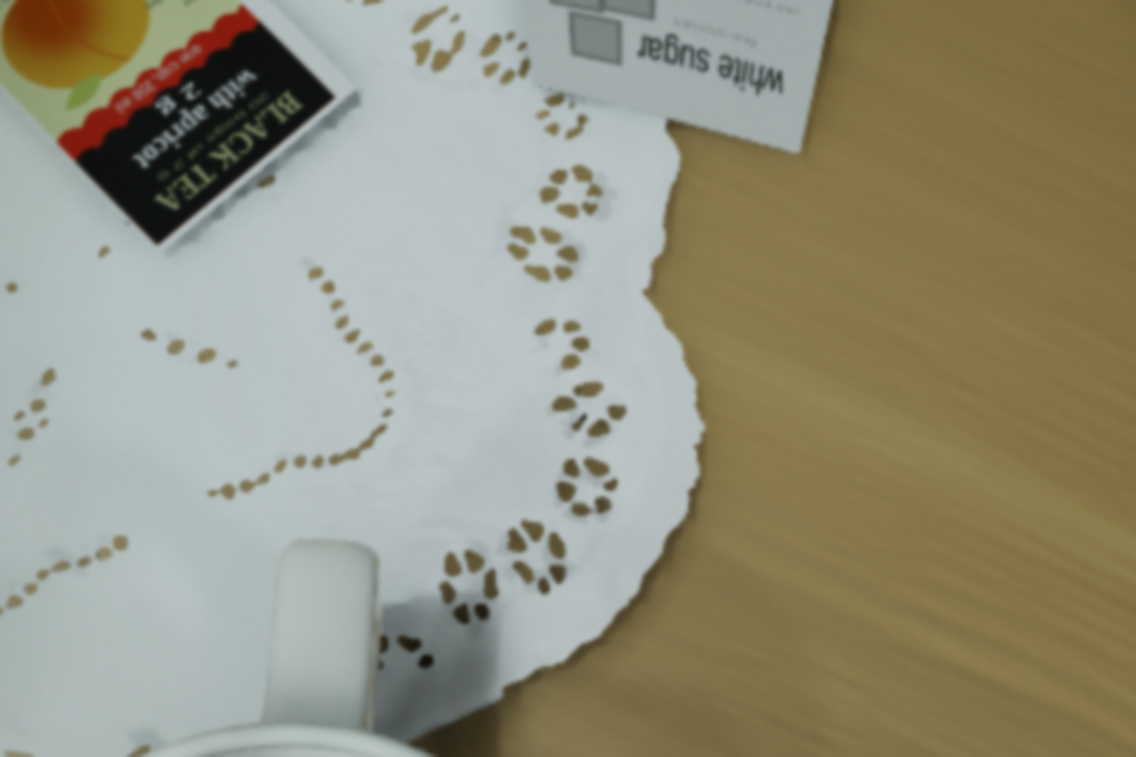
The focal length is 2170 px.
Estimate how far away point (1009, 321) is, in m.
0.464
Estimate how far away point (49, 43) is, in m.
0.440
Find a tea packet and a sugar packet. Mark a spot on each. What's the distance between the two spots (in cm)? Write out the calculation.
Tea packet: pixel (154, 75), depth ≈ 44.1 cm
Sugar packet: pixel (627, 12), depth ≈ 46.0 cm
Difference in the image plane ≈ 9.6 cm
Depth difference = 46.0 - 44.1 = 1.9 cm
Straight-line distance = sqrt(difference in the image plane^2 + depth difference^2) = sqrt(9.6^2 + 1.9^2) = 9.8 cm
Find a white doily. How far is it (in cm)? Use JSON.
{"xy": [114, 415], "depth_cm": 42.8}
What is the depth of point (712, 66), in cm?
46.2
